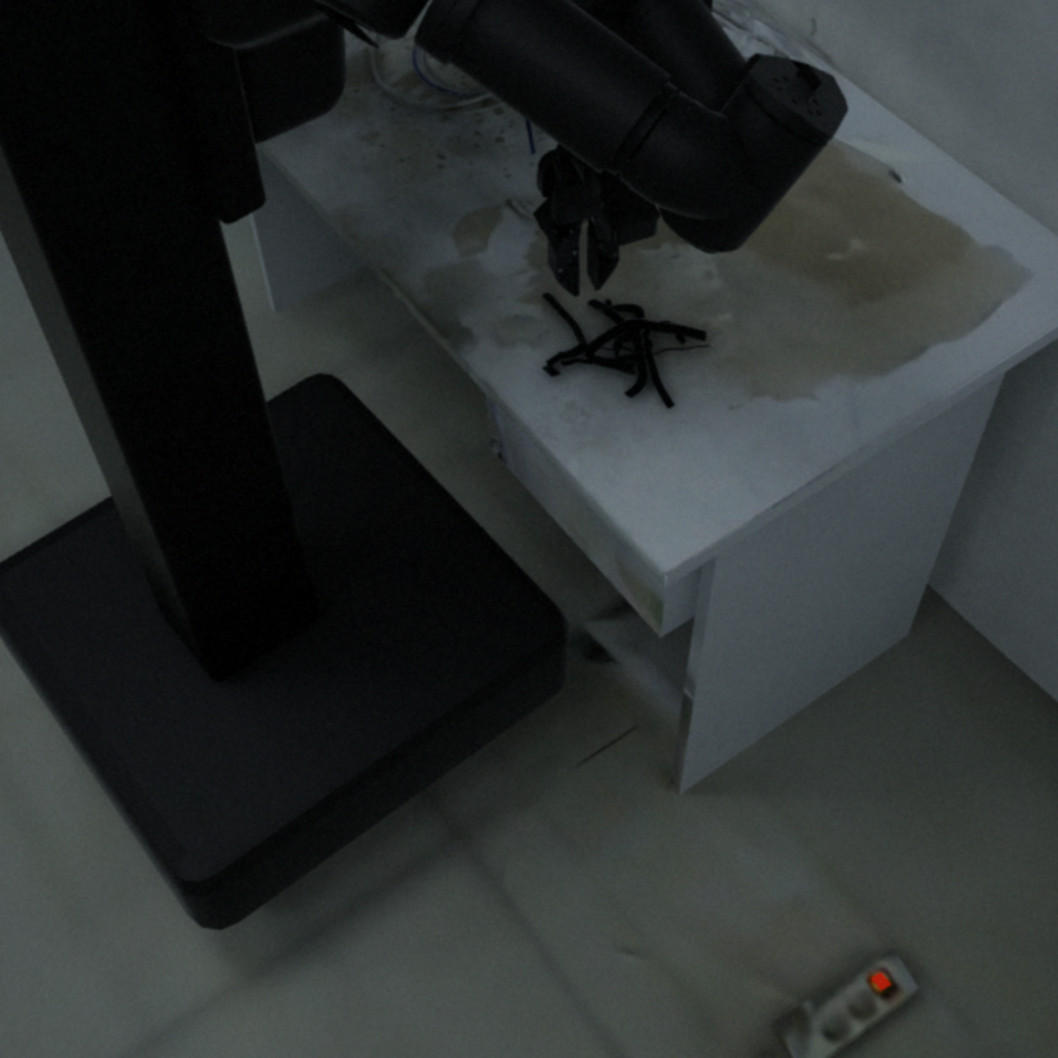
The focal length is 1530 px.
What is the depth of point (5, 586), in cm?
202.9
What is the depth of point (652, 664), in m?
2.193
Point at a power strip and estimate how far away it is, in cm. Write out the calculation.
Position in the image: (823, 1014)
Opposite edges: (785, 1051), (905, 966)
Apparent size = sqrt((905 - 785)^2 + (1051 - 966)^2) = 147 px
True size ≈ 18.5 cm
Depth = focal length * true size / apparent size = 1530 * 18.5 / 147 = 192.6 cm
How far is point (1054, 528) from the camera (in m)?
1.916
